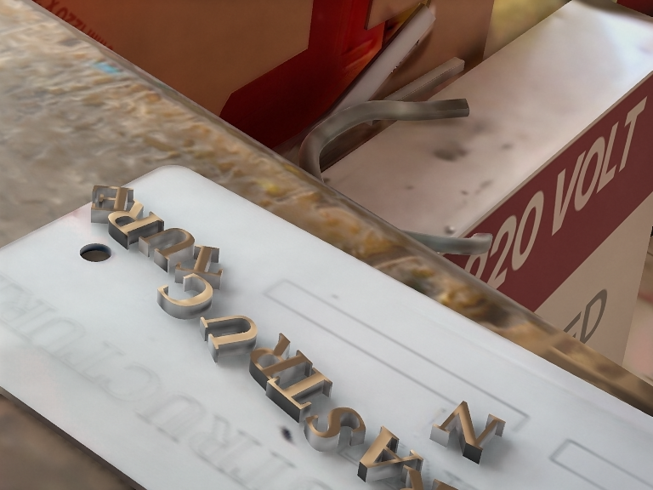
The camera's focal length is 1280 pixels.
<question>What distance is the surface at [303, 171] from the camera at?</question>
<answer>452 mm from the camera.</answer>
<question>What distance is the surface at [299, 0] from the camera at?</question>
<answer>1107 mm from the camera.</answer>
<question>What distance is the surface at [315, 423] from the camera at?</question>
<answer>336 mm from the camera.</answer>
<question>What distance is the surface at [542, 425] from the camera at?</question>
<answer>351 mm from the camera.</answer>
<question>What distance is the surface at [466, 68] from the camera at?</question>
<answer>1429 mm from the camera.</answer>
